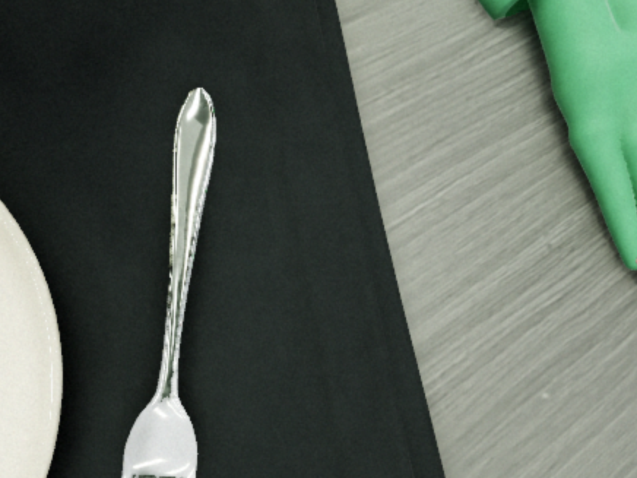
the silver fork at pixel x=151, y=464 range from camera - 14 centimeters
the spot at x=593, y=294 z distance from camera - 23 centimeters
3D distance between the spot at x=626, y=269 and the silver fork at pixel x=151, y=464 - 25 centimeters
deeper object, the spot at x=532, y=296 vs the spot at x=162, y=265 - The spot at x=532, y=296
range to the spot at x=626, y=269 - 24 centimeters
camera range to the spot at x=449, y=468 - 18 centimeters
